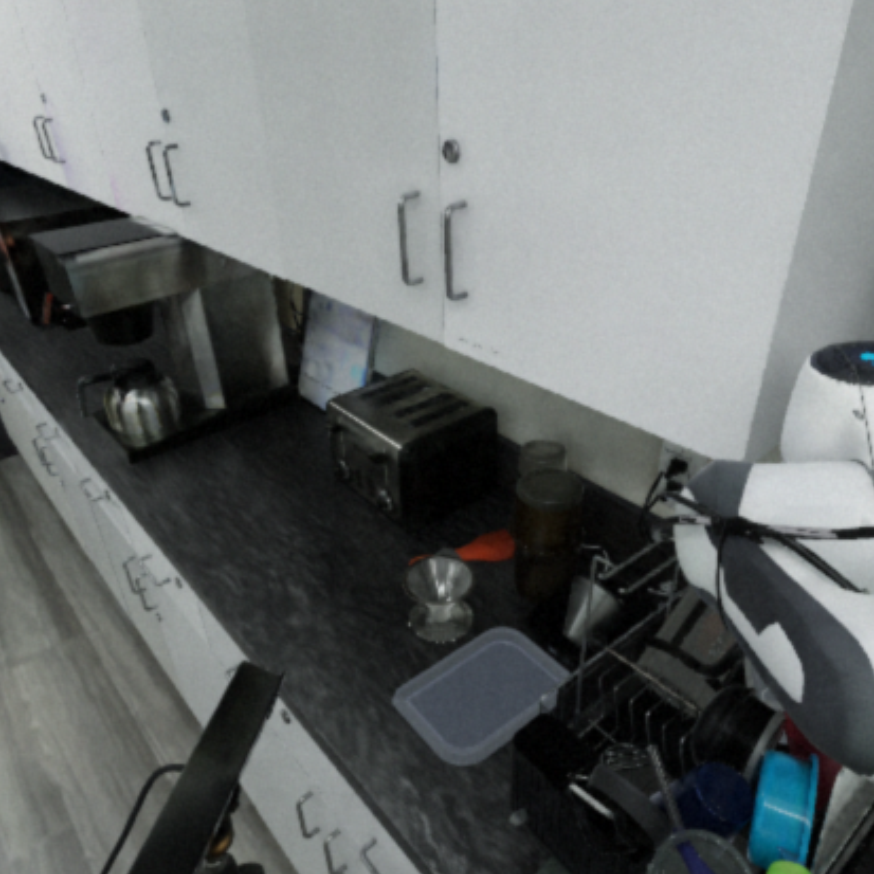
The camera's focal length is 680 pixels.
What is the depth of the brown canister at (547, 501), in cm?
104.3
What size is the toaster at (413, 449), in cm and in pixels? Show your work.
True size ≈ 34.7 cm
Edge pixels: (336, 479), (499, 418)
Size in the image = sqrt((499 - 336)^2 + (479 - 418)^2) = 174 px
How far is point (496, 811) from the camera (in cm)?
81.4
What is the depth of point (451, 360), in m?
1.398
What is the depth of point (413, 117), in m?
0.756
